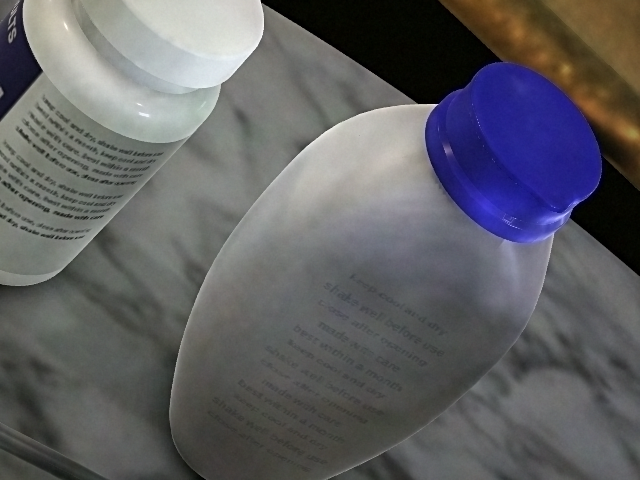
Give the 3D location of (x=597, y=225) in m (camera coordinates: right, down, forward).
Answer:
(0.097, -0.005, 0.762)

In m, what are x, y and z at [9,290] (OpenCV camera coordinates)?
(-0.079, 0.013, 0.555)

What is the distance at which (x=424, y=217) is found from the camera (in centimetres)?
48.8

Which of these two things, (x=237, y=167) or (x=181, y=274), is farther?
(x=237, y=167)

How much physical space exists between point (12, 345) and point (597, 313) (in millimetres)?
238

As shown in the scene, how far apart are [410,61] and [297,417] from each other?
0.818 ft

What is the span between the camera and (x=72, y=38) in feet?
1.652

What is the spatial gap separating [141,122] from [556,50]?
23.9cm

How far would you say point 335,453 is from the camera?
0.542 m

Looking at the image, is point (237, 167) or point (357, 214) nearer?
point (357, 214)

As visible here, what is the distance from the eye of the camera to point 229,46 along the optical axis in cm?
50.5

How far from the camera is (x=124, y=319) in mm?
575

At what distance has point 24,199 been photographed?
526mm

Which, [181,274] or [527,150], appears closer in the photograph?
[527,150]

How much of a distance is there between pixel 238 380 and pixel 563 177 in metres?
0.099

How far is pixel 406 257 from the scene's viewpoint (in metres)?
0.494

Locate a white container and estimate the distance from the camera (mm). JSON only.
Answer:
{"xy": [350, 298], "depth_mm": 503}

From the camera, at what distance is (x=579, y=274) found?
0.720 meters
